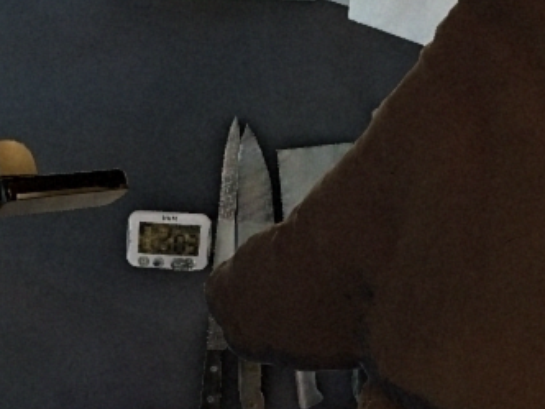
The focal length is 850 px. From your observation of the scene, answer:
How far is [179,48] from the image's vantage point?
0.856 metres

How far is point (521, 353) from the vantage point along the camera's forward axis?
18.6cm

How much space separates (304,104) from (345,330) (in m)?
0.641

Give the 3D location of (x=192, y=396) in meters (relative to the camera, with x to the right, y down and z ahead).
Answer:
(-0.091, 0.219, 0.958)

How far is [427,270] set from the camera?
0.211 m

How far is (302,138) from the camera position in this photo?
887 mm

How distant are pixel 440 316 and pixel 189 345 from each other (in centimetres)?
75.2

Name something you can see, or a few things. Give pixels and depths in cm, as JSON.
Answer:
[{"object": "kitchen timer", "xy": [163, 240], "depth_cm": 86.8}, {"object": "large knife", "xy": [263, 217], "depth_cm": 88.7}]

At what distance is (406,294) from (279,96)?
667 mm

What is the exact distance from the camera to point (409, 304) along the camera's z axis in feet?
0.725

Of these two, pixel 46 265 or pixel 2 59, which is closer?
pixel 2 59

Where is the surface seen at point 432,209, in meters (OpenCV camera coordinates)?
(0.038, 0.001, 0.204)

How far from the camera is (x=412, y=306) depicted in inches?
8.67

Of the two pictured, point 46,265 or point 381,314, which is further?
point 46,265

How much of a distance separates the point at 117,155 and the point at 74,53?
108 millimetres

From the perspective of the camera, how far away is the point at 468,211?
0.197 meters

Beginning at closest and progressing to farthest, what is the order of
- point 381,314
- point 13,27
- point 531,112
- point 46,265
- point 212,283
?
point 531,112 < point 381,314 < point 212,283 < point 13,27 < point 46,265

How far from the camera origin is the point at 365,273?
0.759 feet
